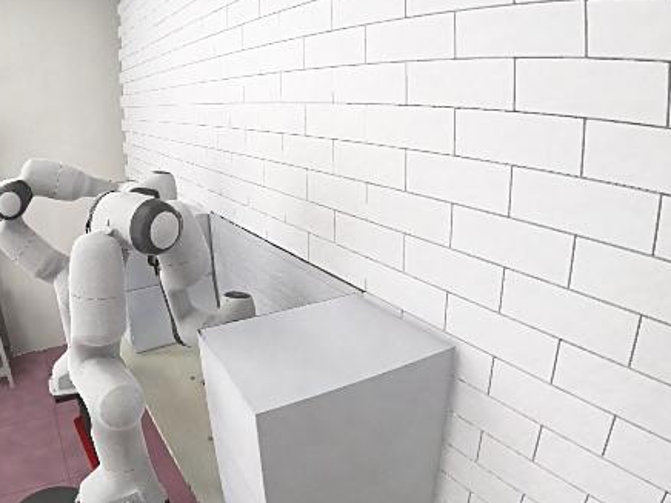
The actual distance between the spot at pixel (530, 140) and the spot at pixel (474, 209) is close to fifteen centimetres.
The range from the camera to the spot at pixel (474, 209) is seventy-six centimetres.
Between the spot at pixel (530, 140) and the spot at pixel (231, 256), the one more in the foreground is the spot at pixel (530, 140).
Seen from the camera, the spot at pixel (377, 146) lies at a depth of ninety-three centimetres.
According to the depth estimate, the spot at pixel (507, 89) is sixty-six centimetres from the camera.
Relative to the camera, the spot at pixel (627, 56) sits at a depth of fifty centimetres.
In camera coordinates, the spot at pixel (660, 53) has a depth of forty-six centimetres.
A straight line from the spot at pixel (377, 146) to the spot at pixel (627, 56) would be fifty-one centimetres long.
